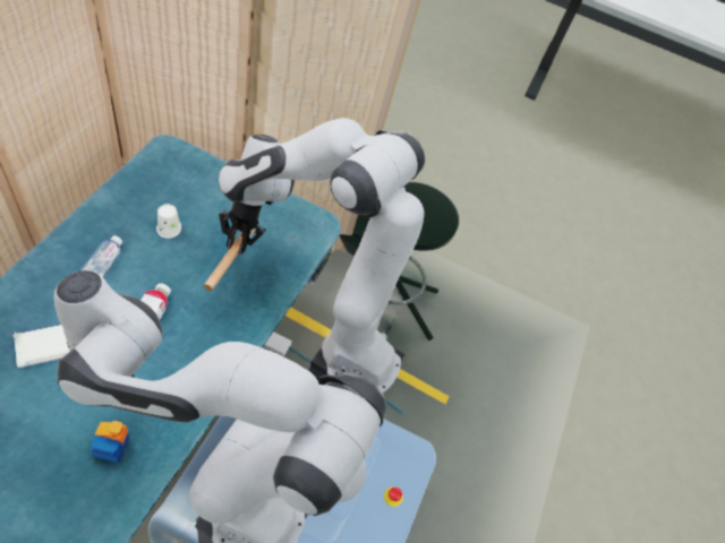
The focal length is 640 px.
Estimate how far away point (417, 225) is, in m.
1.271
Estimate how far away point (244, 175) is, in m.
1.442
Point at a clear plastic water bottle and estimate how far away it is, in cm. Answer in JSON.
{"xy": [111, 247], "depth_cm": 178.5}
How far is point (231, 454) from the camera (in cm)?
114.8
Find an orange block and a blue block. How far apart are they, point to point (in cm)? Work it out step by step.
Orange block: pixel (108, 431), depth ≈ 146.6 cm
Blue block: pixel (104, 449), depth ≈ 145.7 cm
Difference in the image plane ≈ 3.9 cm
Depth difference = 146.6 − 145.7 = 0.9 cm
Straight-line distance = √(difference in the image plane² + depth difference²) = √(3.9² + 0.9²) = 4.0 cm
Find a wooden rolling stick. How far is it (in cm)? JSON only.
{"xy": [228, 260], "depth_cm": 172.2}
